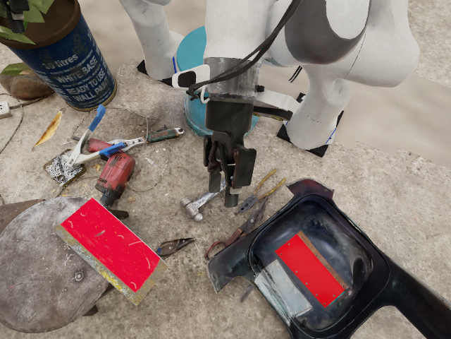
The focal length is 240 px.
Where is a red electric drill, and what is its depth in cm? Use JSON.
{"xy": [119, 169], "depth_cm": 74.2}
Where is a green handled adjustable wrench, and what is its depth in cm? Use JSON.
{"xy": [161, 136], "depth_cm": 83.5}
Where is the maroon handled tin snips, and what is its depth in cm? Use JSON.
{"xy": [257, 216], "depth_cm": 74.5}
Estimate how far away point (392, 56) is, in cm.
48.1
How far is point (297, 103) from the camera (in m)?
0.376
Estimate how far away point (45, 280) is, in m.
0.439
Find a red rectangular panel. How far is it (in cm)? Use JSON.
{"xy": [132, 265], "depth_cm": 45.7}
